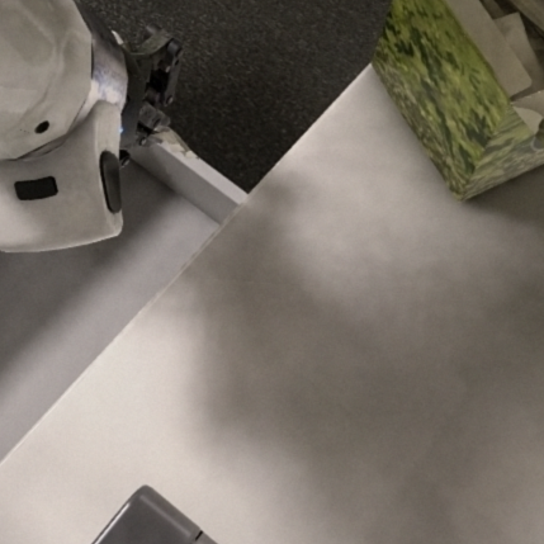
* **farther-by pixel (296,93) vs pixel (207,511):** 121 cm.
* **farther-by pixel (221,109) vs pixel (426,56):** 111 cm.
* **farther-by pixel (200,31) vs pixel (260,346):** 120 cm.
* **lens-to-pixel (531,453) distance:** 53 cm.
